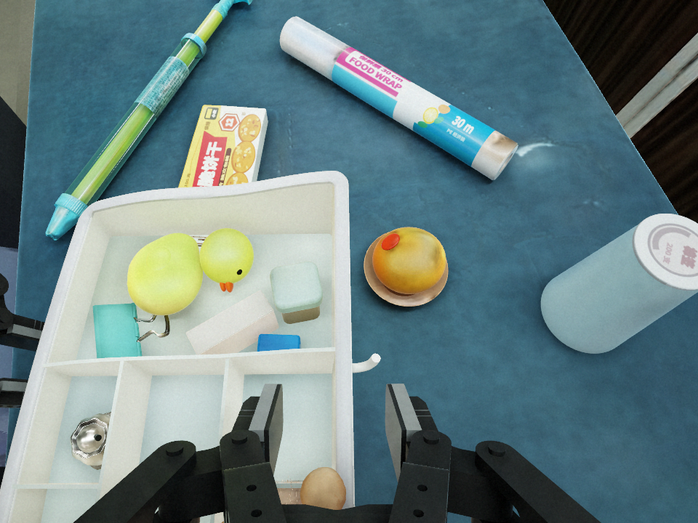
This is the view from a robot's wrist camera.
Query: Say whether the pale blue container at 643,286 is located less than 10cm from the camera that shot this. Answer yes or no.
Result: no
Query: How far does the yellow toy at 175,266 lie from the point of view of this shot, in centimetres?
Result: The yellow toy at 175,266 is at a depth of 24.4cm.
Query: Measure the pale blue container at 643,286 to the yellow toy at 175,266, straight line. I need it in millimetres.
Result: The Euclidean distance from the pale blue container at 643,286 to the yellow toy at 175,266 measures 323mm.
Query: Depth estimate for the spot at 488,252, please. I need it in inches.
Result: The spot at 488,252 appears at a camera distance of 19.4in.
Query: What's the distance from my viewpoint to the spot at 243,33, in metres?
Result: Relative to the camera, the spot at 243,33 sits at a depth of 0.618m.
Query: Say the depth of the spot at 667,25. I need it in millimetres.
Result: Along the camera's viewing axis, the spot at 667,25 is 766mm out.
